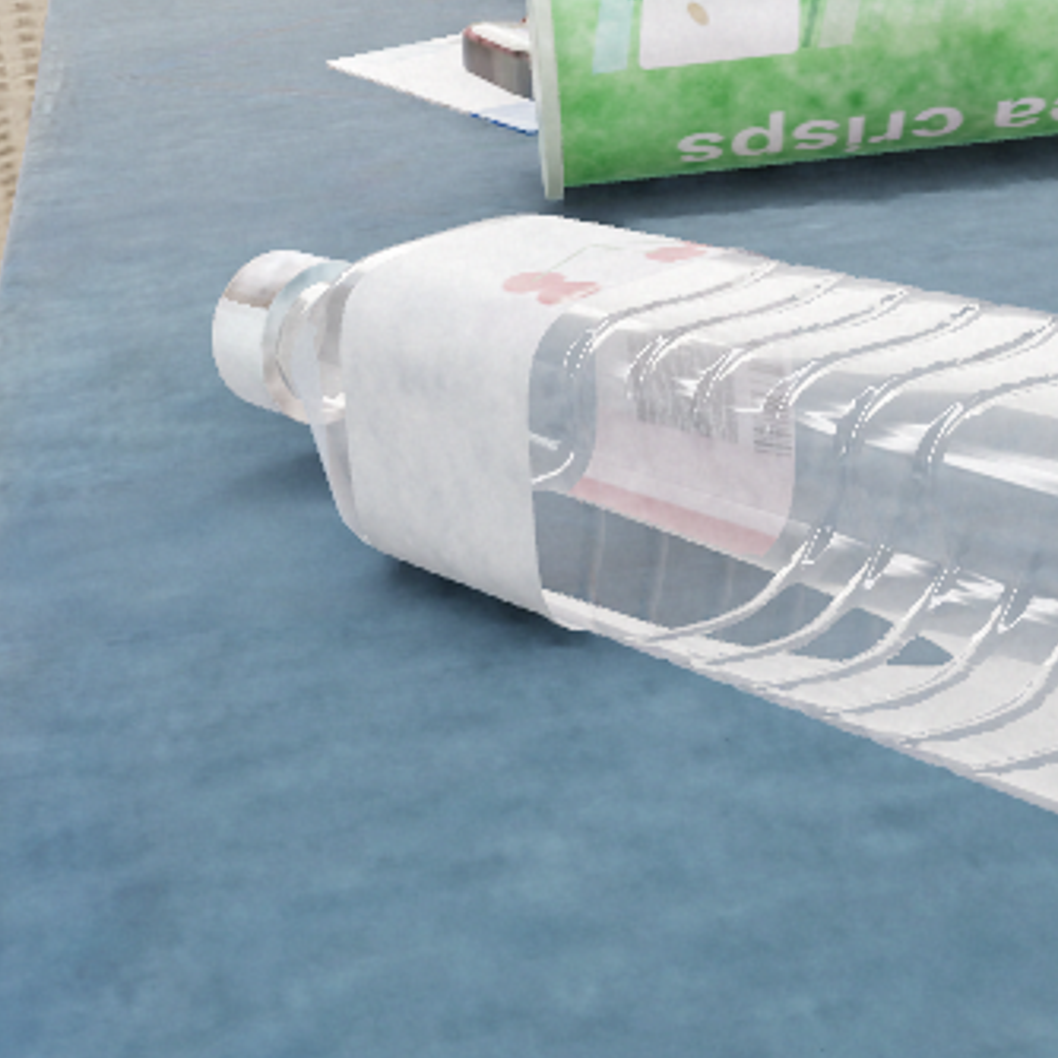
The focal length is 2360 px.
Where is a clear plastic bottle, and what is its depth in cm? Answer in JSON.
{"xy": [917, 502], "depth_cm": 32.2}
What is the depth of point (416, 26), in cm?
94.7
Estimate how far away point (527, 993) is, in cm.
30.7
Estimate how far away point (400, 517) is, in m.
0.425
